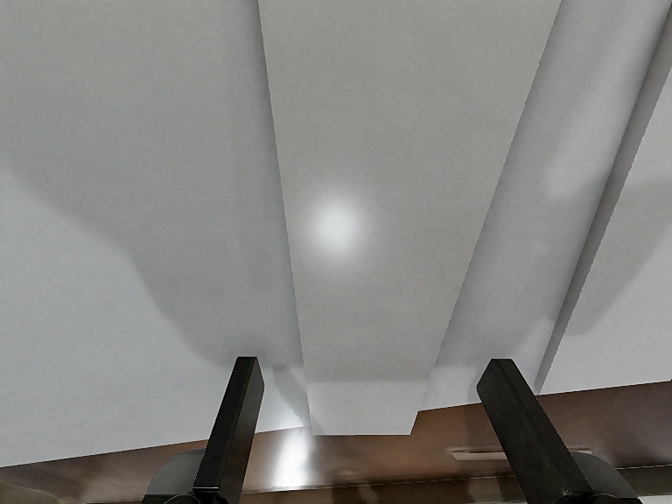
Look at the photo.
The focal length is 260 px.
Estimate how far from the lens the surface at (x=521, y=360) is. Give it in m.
0.117 metres
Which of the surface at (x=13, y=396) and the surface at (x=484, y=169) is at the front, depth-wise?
the surface at (x=484, y=169)
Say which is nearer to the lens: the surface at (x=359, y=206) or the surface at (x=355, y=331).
the surface at (x=359, y=206)
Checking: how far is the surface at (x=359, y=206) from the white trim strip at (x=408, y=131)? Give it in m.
0.021 metres
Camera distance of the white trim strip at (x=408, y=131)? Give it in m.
0.059 metres
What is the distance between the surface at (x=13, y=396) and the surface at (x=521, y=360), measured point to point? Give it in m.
0.244 metres
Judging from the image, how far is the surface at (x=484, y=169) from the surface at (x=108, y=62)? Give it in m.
0.087 metres
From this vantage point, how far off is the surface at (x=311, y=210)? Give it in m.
0.070 metres
